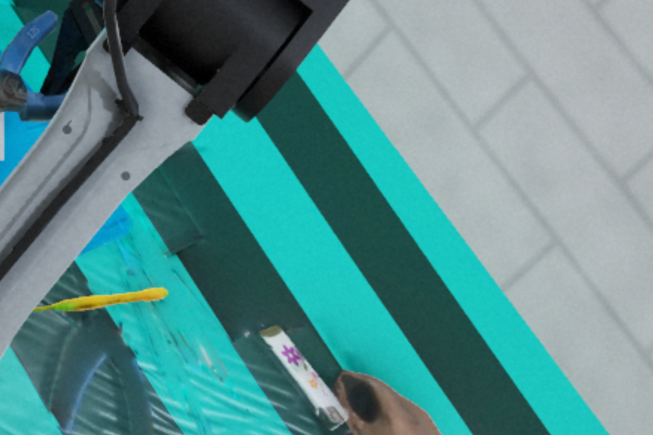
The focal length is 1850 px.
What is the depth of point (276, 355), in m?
1.29
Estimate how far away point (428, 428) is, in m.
1.31
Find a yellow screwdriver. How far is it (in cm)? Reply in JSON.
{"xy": [105, 301], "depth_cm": 121.6}
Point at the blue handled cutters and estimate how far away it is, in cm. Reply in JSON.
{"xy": [18, 49], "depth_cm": 121.8}
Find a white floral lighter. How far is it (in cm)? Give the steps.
Location: (333, 411)
Endpoints: (264, 329), (340, 424)
Size in the image = sqrt((340 - 264)^2 + (424 - 329)^2) = 122 px
Actual size ≈ 8.6 cm
Distance = focal length * actual size / size in the image = 1850 * 8.6 / 122 = 130.4 cm
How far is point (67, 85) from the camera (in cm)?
121.9
